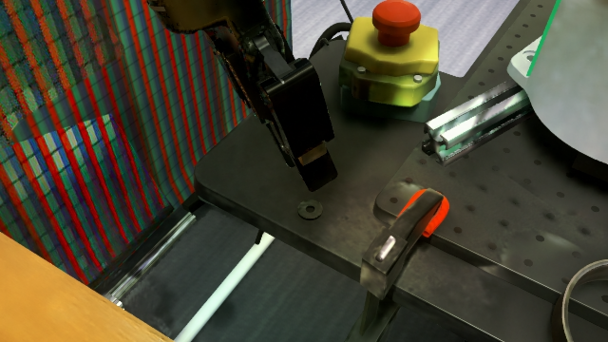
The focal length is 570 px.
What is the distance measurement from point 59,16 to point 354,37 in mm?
581

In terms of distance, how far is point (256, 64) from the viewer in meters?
0.290

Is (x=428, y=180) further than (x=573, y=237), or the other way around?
(x=428, y=180)

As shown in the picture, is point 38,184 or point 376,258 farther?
point 38,184

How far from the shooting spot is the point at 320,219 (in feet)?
1.399

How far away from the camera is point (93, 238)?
3.689ft

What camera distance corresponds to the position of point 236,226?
1513 millimetres

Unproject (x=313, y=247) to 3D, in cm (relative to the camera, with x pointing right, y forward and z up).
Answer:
(0.7, 41.5, -5.6)

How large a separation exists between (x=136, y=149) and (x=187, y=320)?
1.402ft

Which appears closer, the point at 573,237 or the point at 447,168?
the point at 573,237

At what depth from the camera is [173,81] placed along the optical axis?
116.7 cm

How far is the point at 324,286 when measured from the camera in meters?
1.383

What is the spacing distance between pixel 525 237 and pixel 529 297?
1.69 inches

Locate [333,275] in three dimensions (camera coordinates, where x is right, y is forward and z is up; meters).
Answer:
(0.074, 1.405, -0.258)

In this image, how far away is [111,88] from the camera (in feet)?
3.368

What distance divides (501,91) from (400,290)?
0.201 m

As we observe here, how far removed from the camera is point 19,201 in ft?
3.088
